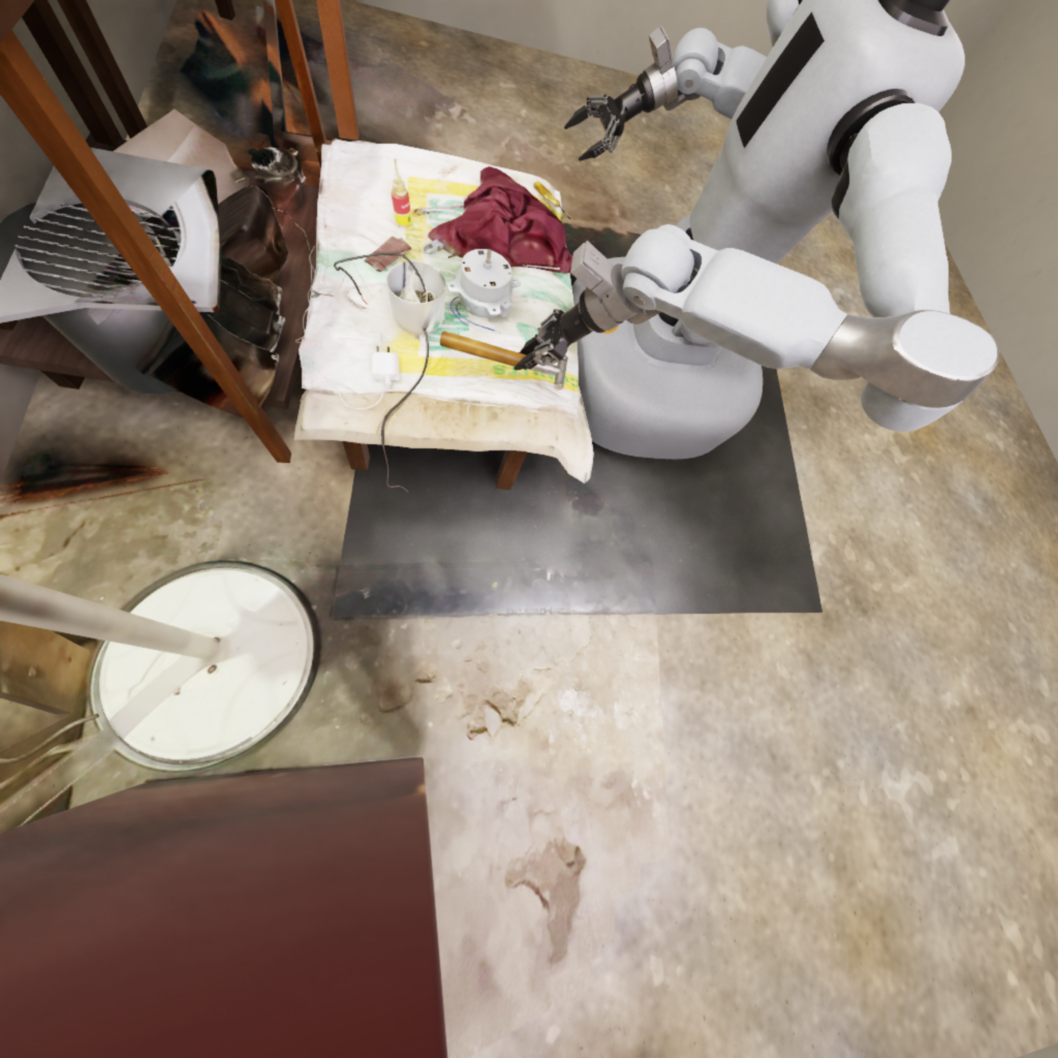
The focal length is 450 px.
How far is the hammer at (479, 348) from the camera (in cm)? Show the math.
Physical span ≈ 14.7 cm
Opposite edges: (440, 337), (519, 360)
Span in the image = √((519 − 440)² + (360 − 337)²) = 82 px
Depth = focal length × physical span ÷ span in the image = 450 × 14.7 ÷ 82 = 80.7 cm
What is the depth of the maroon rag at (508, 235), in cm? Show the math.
Physical span ≈ 26.4 cm
Opposite edges: (464, 202), (557, 272)
Span in the image = √((557 − 464)² + (272 − 202)²) = 116 px
Depth = focal length × physical span ÷ span in the image = 450 × 26.4 ÷ 116 = 102.4 cm
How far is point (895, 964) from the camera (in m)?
1.022
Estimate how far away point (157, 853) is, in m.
0.446
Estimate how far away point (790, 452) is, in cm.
148.9
